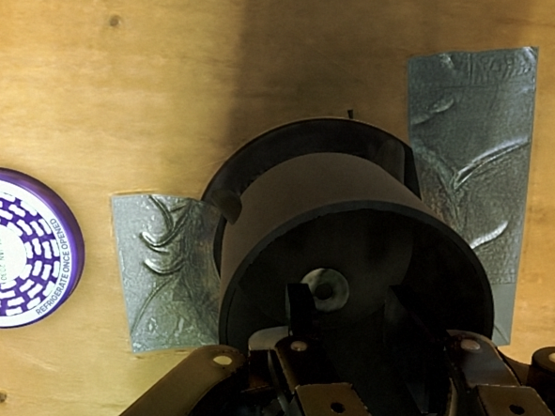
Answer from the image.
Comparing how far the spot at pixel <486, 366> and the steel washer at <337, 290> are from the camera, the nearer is the spot at pixel <486, 366>.
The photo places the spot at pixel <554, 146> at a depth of 20.5 cm.
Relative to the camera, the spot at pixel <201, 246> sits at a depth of 19.9 cm.
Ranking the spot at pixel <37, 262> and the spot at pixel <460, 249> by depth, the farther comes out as the spot at pixel <37, 262>.
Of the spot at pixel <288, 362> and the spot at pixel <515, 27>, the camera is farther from the spot at pixel <515, 27>.
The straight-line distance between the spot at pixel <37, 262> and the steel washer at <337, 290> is 12.0 cm.
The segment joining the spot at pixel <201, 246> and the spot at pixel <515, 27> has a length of 14.2 cm.
